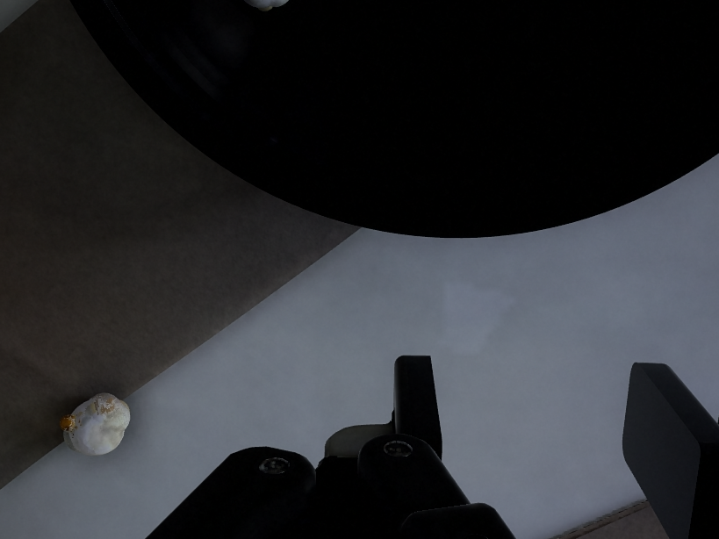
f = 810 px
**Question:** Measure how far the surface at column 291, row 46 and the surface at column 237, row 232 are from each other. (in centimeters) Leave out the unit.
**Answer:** 5.6

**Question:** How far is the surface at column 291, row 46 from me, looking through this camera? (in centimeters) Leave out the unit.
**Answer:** 22.2

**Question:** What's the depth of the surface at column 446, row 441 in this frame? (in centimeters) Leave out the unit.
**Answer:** 26.2

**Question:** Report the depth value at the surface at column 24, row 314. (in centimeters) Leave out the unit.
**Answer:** 25.0

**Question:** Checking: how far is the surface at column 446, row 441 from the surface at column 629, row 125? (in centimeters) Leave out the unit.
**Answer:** 12.2

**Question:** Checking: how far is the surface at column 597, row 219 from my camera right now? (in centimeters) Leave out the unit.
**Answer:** 23.9

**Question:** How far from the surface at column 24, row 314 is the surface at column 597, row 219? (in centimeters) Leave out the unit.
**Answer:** 17.7

